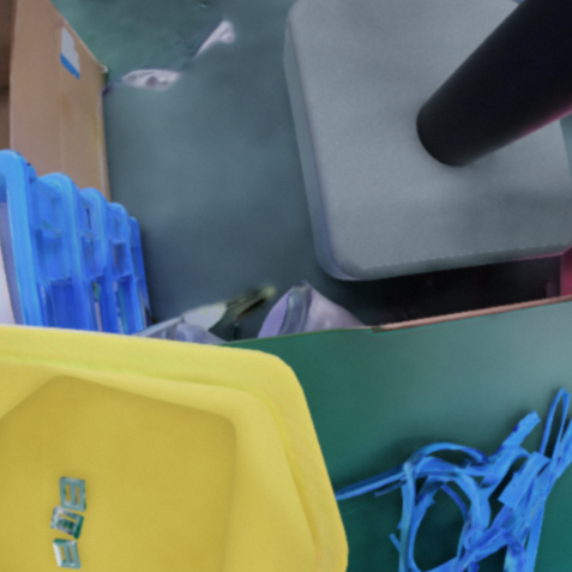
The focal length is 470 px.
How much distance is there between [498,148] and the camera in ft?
2.00

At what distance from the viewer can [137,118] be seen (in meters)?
0.96

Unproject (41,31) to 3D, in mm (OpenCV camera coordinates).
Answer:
(-389, -424, 625)

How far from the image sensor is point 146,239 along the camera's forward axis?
3.179 ft

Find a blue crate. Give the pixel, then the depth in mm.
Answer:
[113, 277], 727 mm

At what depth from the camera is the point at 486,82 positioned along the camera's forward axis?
479 mm

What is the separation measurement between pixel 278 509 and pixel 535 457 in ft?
0.55

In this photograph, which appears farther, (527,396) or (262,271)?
(262,271)

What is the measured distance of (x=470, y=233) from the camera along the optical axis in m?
0.74

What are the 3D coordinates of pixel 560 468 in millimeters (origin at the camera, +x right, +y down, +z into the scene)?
(184, 116, 261)

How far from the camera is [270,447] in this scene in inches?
6.51

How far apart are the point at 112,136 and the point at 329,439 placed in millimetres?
910

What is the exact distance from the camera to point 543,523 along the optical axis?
0.901ft

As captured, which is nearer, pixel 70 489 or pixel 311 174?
pixel 70 489

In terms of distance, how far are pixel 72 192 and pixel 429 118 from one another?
20.33 inches

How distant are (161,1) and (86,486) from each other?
3.557ft

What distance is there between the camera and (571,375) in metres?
0.27

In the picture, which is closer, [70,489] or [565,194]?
[70,489]
